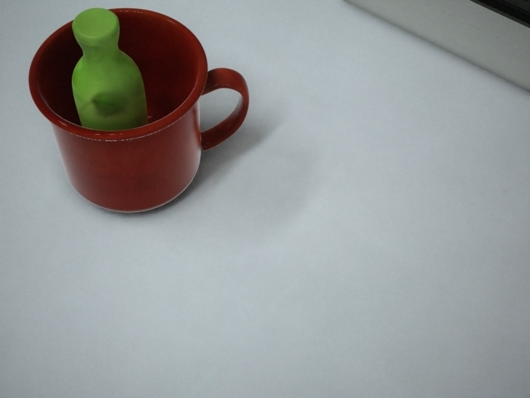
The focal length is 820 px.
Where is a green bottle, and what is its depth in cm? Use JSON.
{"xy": [100, 66], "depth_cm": 38.5}
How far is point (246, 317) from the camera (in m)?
0.426
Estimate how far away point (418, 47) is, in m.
0.540
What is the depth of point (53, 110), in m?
0.438
